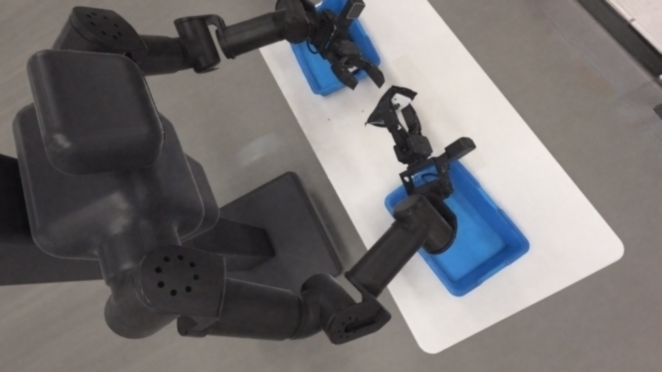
When the black packet at pixel <396, 93> and the point at <247, 122> are compared by distance to the camera, the closer is the black packet at pixel <396, 93>.
The real-world distance between the point at <410, 370> and the black packet at pixel <396, 93> is approximately 1359 mm.
Between the point at <34, 171> and the point at <106, 163>, the distance is 156 mm.
When the point at <629, 126> and the point at <395, 273> are compared by camera distance, the farther is the point at <629, 126>.
The distance between the lens and the point at <34, 171> is 421 mm.
Of the point at <484, 153> and the point at <410, 370>, the more distant from the viewpoint is the point at <410, 370>.
